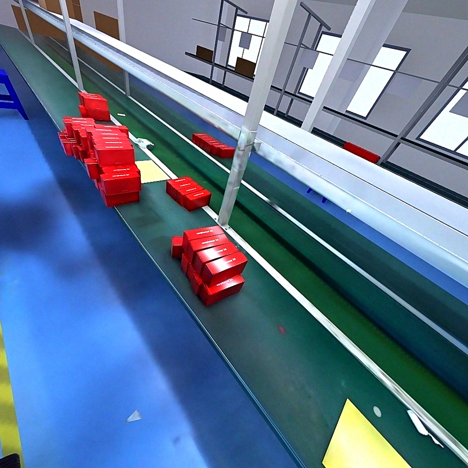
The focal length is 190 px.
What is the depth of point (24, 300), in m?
0.97
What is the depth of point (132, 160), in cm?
75.9
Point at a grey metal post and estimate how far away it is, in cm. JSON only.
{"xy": [280, 19], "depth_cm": 44.5}
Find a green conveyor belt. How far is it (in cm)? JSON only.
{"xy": [319, 276], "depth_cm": 78.6}
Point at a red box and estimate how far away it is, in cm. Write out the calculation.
Location: (193, 198)
Edge pixels: (184, 204), (211, 196)
Size in the image = sqrt((211 - 184)^2 + (204 - 196)^2) = 28 px
Physical size: about 13.3 cm
Distance from the camera = focal length * physical size / size in the image = 190 * 13.3 / 28 = 90.2 cm
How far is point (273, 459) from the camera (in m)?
0.79
